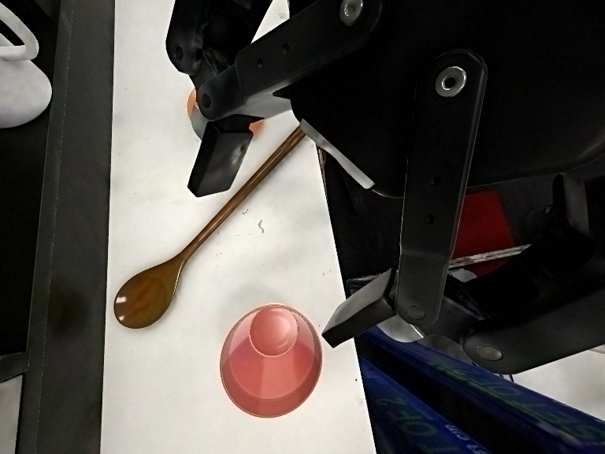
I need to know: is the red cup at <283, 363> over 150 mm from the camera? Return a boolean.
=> true
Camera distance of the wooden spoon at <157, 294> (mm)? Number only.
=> 229
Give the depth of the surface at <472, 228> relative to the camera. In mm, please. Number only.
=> 1292
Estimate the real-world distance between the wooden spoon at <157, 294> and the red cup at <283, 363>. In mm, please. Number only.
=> 150
